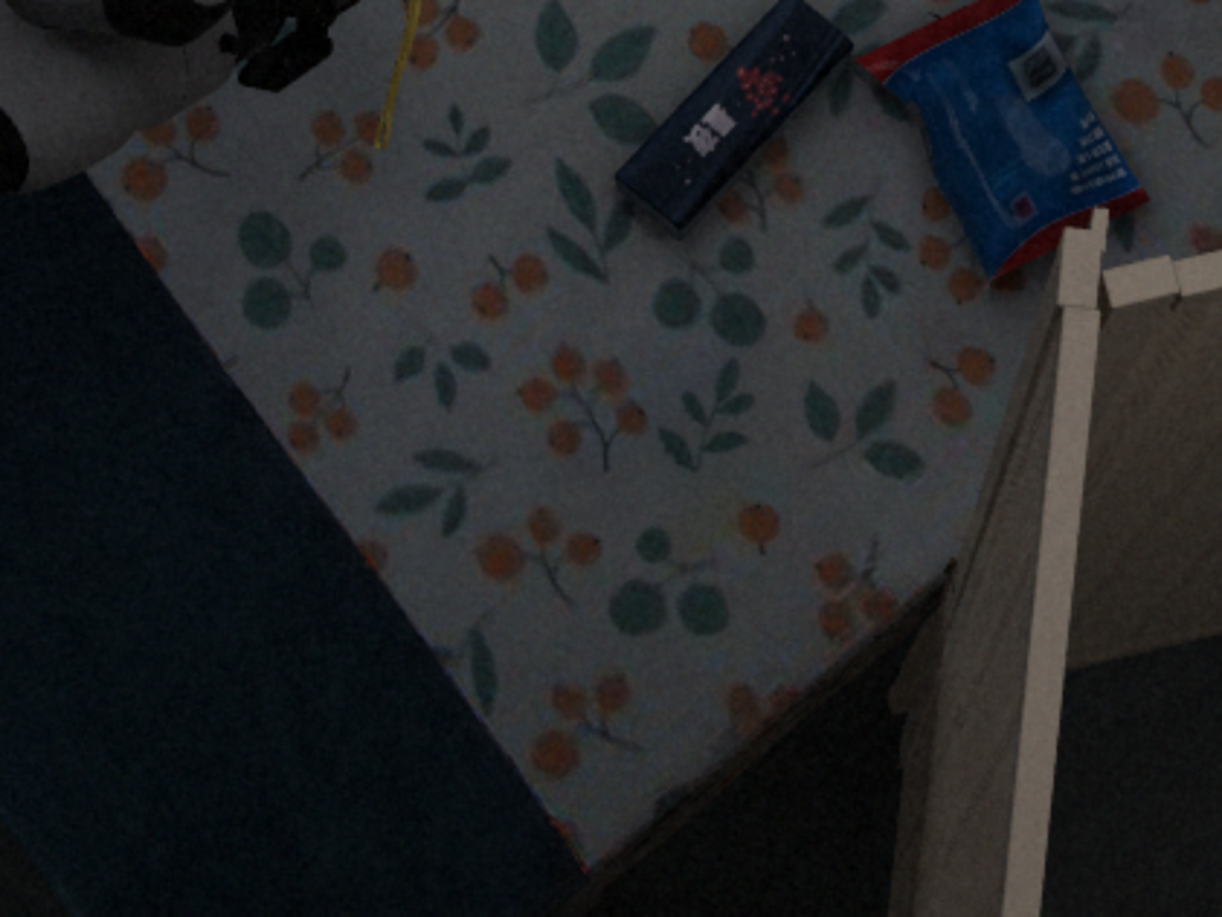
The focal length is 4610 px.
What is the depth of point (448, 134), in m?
2.860
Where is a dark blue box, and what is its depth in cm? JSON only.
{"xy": [695, 166], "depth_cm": 281.3}
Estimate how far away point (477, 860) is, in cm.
277.3
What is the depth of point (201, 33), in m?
2.393
